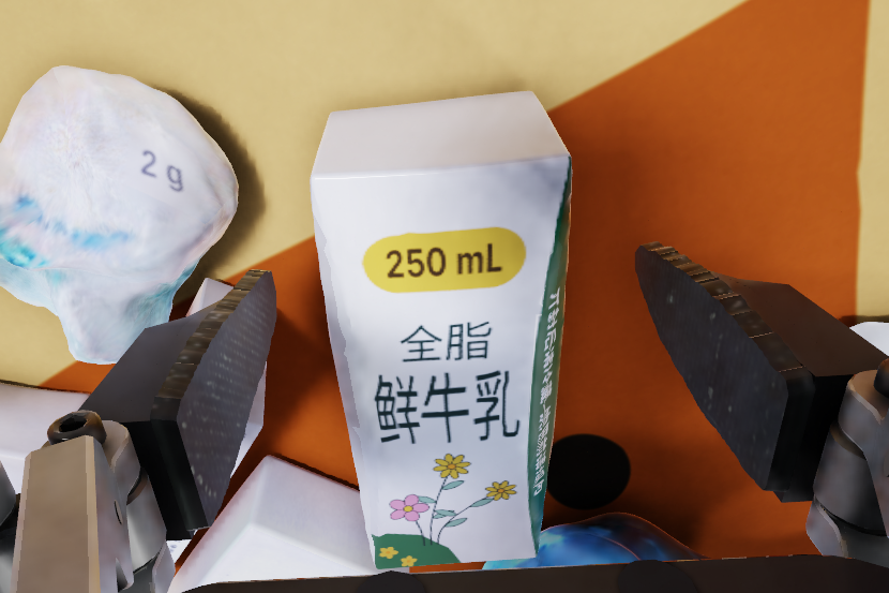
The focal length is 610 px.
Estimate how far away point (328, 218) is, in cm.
11.7
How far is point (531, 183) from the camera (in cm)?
11.4
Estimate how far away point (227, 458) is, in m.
0.091
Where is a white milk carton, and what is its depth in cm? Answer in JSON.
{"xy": [428, 325], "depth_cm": 13.0}
